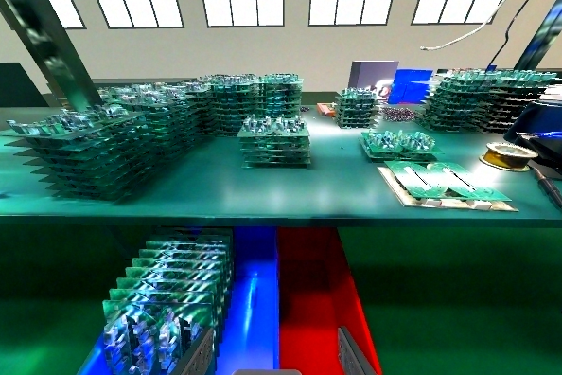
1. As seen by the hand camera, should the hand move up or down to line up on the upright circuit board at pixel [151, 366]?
Down.
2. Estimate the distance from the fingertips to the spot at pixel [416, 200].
378 millimeters.
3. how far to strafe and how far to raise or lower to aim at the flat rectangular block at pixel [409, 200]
265 millimeters to the right, 126 millimeters up.
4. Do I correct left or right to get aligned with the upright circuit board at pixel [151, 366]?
Left.
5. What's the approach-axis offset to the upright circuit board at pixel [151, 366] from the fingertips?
186 millimeters.
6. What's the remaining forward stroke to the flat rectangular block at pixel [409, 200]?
220 millimeters.
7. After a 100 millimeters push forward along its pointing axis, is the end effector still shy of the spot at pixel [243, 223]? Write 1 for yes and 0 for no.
1
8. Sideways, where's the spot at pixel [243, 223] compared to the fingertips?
69 millimeters to the left.
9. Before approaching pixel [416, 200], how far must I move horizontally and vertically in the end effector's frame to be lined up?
281 millimeters to the right, 126 millimeters up.
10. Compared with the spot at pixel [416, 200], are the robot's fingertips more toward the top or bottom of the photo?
Bottom.
